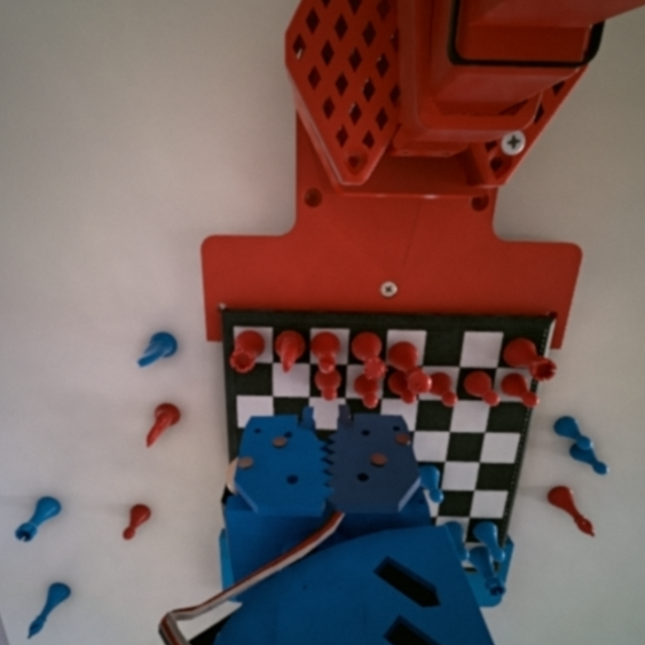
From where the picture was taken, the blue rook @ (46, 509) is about 251 millimeters away.
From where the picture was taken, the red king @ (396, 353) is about 203 millimeters away.
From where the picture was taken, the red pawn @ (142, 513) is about 256 millimeters away.
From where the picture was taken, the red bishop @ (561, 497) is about 257 millimeters away.
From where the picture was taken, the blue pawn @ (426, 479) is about 228 millimeters away.
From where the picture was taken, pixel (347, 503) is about 100 millimeters away.
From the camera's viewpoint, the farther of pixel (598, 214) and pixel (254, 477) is pixel (598, 214).
